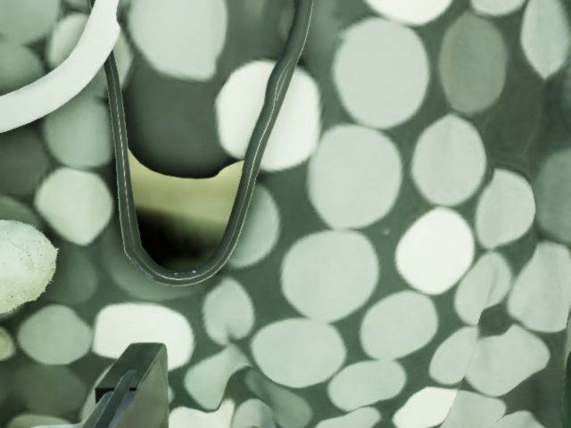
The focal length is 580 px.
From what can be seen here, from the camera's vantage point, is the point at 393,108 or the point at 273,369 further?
the point at 273,369

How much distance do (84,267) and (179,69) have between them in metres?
0.09

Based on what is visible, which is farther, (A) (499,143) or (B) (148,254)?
(A) (499,143)

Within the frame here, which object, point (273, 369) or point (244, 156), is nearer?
point (244, 156)

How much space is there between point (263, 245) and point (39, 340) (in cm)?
10.4

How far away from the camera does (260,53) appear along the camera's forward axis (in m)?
0.23

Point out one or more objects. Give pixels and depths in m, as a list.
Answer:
- white clothes hanger (34, 101): 0.199 m

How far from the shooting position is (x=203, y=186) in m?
0.23

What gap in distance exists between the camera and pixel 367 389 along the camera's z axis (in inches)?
11.71

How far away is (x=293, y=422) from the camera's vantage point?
11.82 inches

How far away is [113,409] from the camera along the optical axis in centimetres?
8.8

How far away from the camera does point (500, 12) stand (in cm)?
25.7

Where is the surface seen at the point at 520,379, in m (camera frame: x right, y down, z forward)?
(0.141, 0.099, 0.347)

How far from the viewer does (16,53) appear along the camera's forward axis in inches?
8.09

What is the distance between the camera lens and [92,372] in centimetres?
26.3

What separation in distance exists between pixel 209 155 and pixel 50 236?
71mm

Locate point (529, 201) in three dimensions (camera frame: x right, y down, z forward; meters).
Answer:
(0.119, -0.006, 0.282)

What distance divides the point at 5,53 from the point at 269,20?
0.10 metres
